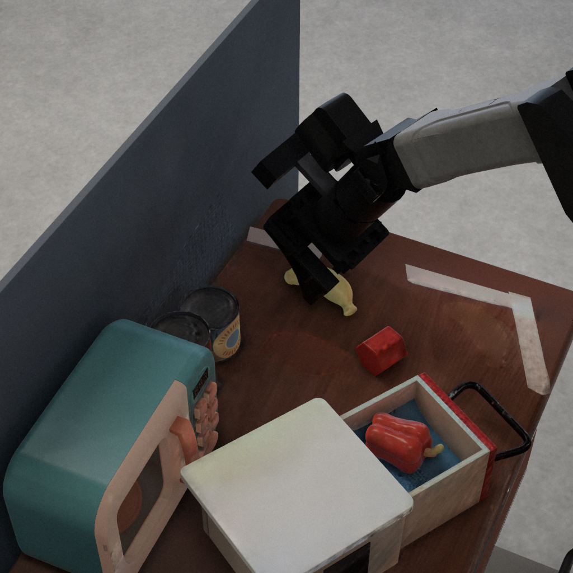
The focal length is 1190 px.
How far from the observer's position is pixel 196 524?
1.144 meters

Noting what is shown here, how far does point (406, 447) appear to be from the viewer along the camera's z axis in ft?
3.636

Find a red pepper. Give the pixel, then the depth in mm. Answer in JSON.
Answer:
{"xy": [404, 451], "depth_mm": 1108}

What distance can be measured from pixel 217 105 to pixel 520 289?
0.408 metres

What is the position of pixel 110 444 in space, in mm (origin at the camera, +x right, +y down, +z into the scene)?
(-152, 137, 1026)

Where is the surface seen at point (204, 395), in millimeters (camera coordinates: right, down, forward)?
(-78, 104, 1131)

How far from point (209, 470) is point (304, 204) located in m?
0.334

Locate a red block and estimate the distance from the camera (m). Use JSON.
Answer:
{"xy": [385, 347], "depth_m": 1.251}

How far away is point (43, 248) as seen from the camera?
1003 mm

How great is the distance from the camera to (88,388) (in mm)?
1070

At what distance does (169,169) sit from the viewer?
1184mm

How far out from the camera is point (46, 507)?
3.310ft

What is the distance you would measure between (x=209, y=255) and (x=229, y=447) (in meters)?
0.330

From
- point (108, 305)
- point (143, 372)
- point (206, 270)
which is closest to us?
point (143, 372)

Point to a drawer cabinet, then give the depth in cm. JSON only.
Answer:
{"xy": [313, 459], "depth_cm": 107.5}

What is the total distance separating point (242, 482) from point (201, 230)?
0.351 meters

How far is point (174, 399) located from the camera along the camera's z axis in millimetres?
1064

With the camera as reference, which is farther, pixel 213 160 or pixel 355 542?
pixel 213 160

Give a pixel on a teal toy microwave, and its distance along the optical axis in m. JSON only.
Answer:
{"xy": [92, 470], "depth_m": 1.008}

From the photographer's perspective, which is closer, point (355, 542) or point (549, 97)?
point (549, 97)

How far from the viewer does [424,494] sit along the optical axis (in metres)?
1.079
